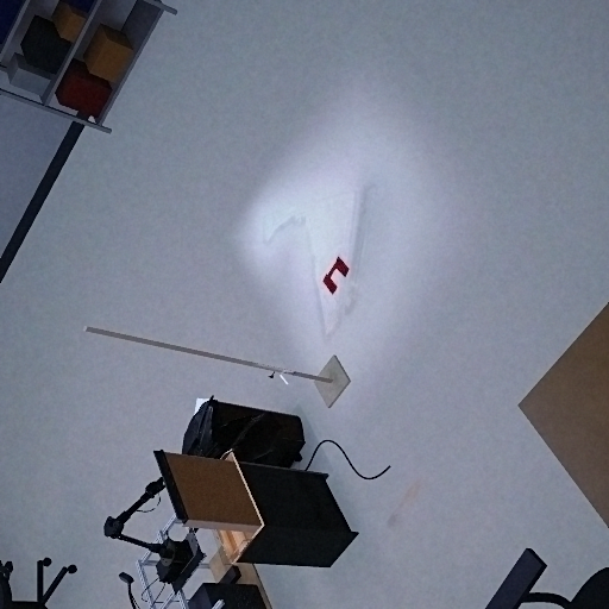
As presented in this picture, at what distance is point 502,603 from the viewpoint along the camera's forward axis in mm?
2704

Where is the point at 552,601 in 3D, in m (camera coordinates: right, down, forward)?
(0.730, 0.874, 2.822)

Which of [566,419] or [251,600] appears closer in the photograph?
[566,419]

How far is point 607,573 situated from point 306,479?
177.7 centimetres

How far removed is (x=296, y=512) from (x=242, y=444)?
0.46 meters

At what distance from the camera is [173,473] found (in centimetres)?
378.5

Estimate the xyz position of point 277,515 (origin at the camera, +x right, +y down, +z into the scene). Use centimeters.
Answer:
(-11.0, 87.1, 395.3)

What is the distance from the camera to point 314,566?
13.830 ft

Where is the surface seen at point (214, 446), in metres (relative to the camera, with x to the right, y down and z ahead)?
(-0.395, 0.625, 4.218)

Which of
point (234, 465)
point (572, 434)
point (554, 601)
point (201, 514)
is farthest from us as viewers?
point (234, 465)

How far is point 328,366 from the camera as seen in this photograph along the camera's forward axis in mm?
4542

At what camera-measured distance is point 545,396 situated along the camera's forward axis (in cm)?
269.9

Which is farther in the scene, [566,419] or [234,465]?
[234,465]

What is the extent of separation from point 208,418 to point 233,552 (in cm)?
61.9

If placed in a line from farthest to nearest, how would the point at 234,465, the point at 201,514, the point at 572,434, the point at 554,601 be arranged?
the point at 234,465 → the point at 201,514 → the point at 554,601 → the point at 572,434

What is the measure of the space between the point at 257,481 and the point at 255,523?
261 mm

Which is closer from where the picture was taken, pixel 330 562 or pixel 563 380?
pixel 563 380

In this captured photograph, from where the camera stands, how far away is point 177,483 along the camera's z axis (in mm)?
3755

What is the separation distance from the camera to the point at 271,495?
4.04 meters

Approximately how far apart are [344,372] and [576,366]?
190.1cm

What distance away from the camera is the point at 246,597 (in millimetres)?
4253

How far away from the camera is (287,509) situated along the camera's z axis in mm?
4022

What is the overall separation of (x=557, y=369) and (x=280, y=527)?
1.64m
